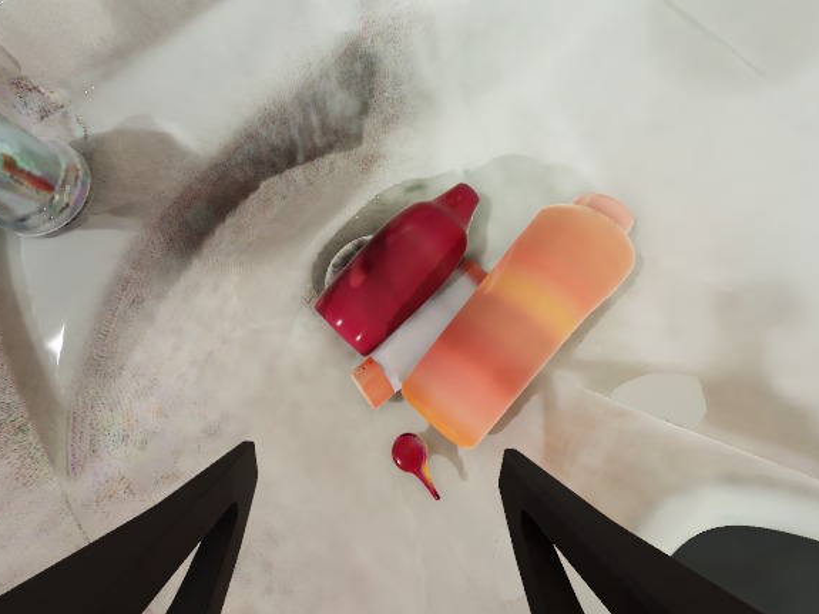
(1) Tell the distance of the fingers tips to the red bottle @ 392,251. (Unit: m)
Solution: 0.218 m
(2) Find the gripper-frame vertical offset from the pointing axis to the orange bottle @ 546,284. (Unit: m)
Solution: 0.005 m up
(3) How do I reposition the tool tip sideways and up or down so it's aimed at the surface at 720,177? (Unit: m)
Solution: 0.223 m right / 0.074 m up
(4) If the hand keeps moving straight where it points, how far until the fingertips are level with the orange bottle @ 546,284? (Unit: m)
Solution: 0.152 m
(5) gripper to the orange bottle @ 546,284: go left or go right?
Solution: right
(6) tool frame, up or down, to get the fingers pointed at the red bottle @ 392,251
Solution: up
